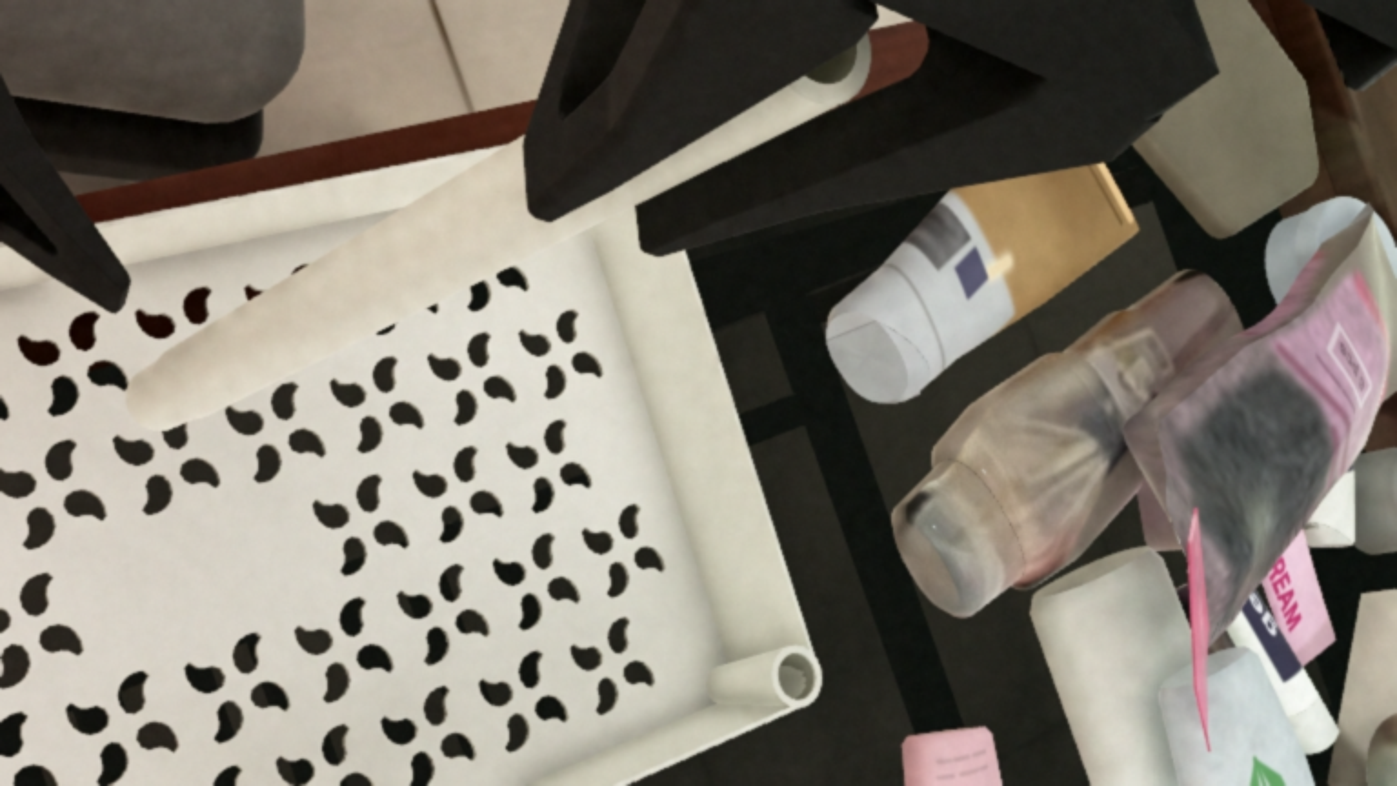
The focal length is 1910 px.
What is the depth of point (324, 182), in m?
0.527
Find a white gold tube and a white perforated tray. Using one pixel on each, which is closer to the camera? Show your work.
White gold tube: pixel (981, 279), depth: about 69.3 cm
White perforated tray: pixel (655, 324), depth: about 60.7 cm
Depths: 60.7 < 69.3
Closer to the camera: white perforated tray
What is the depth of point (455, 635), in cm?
56.7
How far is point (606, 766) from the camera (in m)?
0.565
